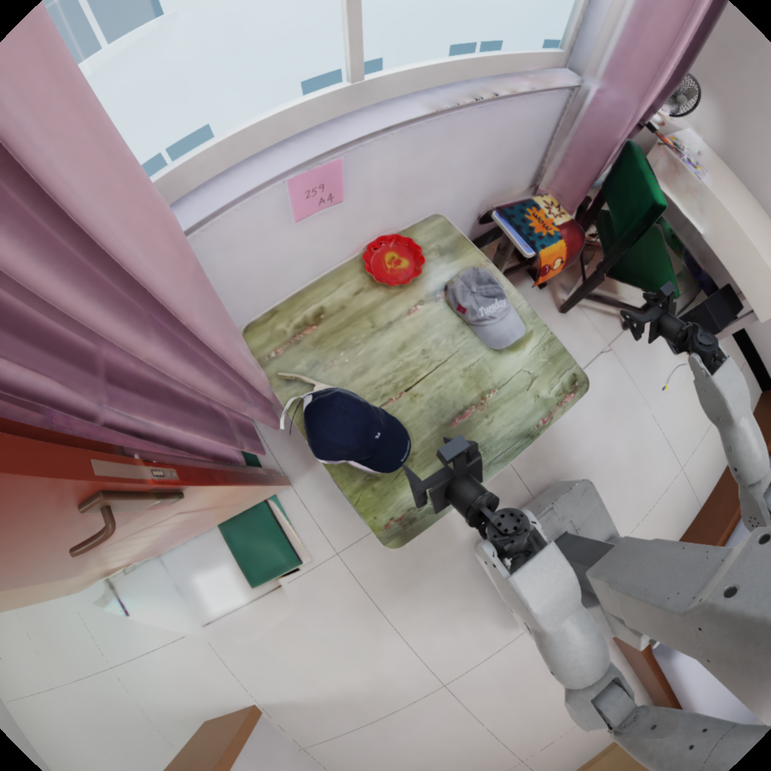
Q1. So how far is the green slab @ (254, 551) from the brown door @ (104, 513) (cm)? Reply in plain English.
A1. About 106.7 cm.

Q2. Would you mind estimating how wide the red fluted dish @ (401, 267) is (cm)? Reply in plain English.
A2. Around 18.6 cm, I'd say.

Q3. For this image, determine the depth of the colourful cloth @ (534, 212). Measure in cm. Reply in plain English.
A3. I'd say 124.2 cm.

